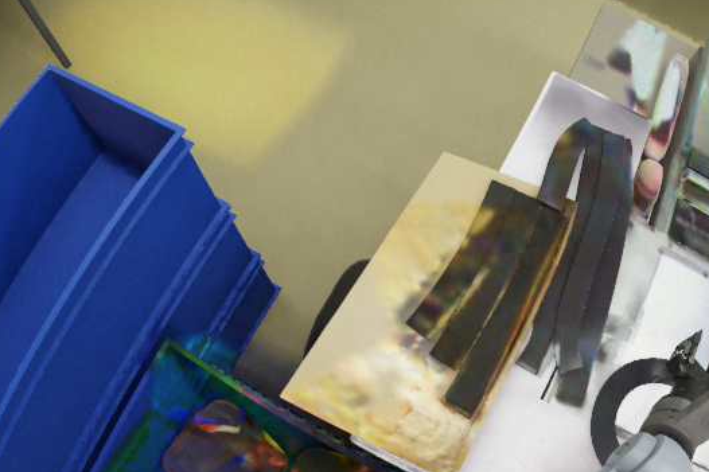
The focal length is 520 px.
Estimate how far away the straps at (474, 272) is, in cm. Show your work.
Real size ~ 11.0 cm
Opposite edges: (452, 259), (502, 289)
Size in pixels = sqrt((502 - 452)**2 + (289 - 259)**2) = 58 px
Distance = focal length * real size / size in pixels = 520 * 11.0 / 58 = 98.6 cm
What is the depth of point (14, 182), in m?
1.055
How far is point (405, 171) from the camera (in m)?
2.081
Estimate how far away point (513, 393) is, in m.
0.896
